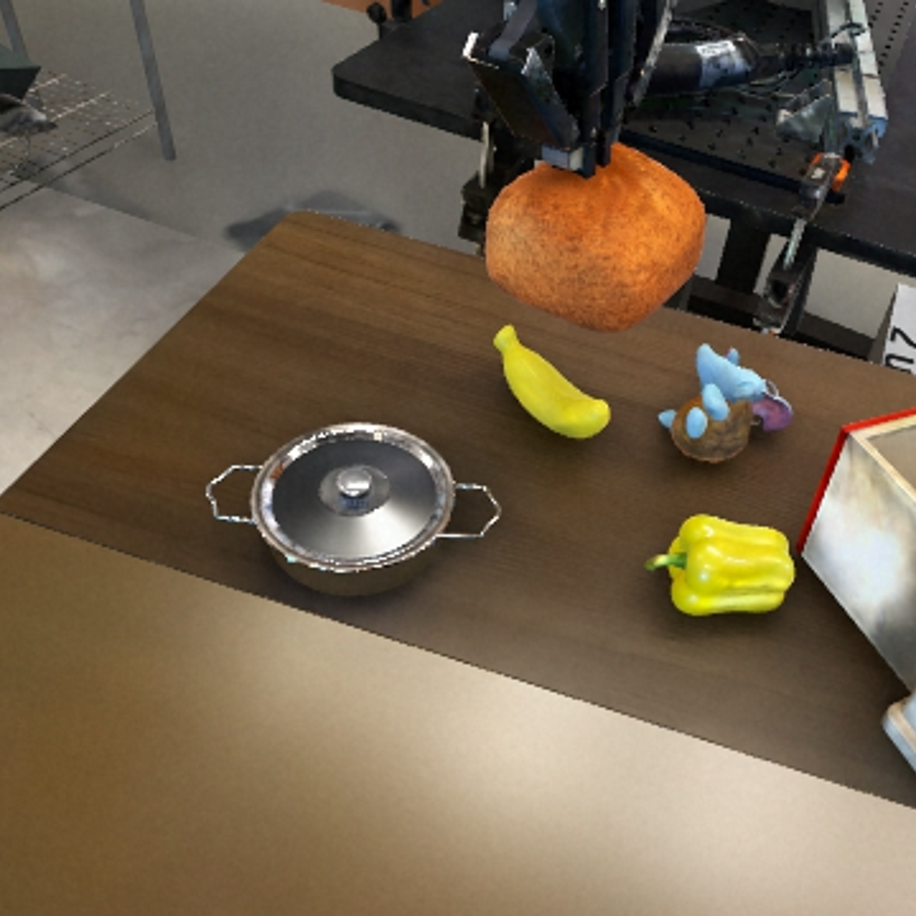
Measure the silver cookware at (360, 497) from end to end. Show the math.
Physical size ≈ 9.0 cm
Edges: (260, 497), (444, 497)
Size in pixels = 444 − 260 = 184 px
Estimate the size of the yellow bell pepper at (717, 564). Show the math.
Physical size ≈ 7.4 cm
Edges: (643, 564), (793, 564)
Size in pixels = 793 − 643 = 150 px
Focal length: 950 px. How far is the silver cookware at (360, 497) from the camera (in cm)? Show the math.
Depth = focal length × physical size / size in pixels = 950 × 9.0 / 184 = 46.5 cm
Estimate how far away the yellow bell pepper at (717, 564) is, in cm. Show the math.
Depth = focal length × physical size / size in pixels = 950 × 7.4 / 150 = 46.9 cm
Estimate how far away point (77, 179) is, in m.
1.939
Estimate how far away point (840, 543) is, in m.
0.482
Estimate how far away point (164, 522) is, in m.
0.487
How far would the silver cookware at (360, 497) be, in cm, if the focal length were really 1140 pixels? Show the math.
Depth = focal length × physical size / size in pixels = 1140 × 9.0 / 184 = 55.8 cm
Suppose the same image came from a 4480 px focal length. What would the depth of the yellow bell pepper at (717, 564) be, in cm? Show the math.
Depth = focal length × physical size / size in pixels = 4480 × 7.4 / 150 = 221.0 cm
